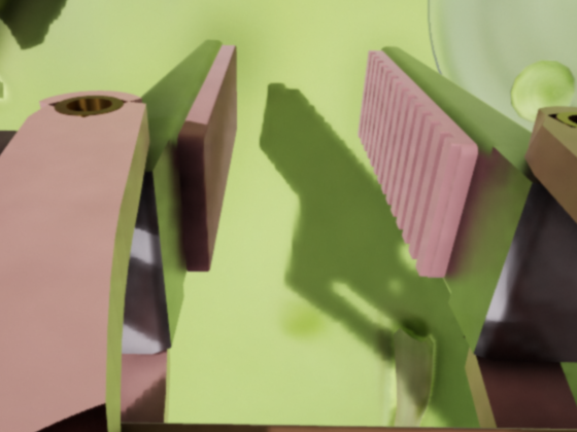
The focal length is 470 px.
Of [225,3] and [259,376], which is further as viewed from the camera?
[259,376]

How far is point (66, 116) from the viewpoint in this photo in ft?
0.131

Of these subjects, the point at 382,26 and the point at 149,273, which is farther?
the point at 382,26

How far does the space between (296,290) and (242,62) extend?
0.071m

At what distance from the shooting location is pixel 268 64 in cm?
13.0

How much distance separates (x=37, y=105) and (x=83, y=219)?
12.4 cm

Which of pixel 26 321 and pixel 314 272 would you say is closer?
pixel 26 321

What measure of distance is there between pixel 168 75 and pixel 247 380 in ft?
0.384

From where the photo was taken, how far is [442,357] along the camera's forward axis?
0.161 m

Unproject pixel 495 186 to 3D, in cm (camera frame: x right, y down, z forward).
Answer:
(2.2, -0.3, 5.1)

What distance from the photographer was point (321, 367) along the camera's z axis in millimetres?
160

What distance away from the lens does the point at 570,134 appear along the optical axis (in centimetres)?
4.2

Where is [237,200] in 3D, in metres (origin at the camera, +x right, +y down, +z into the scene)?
(-0.015, -0.005, 0.141)

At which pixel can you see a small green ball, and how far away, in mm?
(553, 77), 123 mm

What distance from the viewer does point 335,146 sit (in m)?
0.137

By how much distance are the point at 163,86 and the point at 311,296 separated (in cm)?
9.9

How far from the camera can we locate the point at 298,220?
144mm

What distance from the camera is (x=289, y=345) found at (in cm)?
15.7
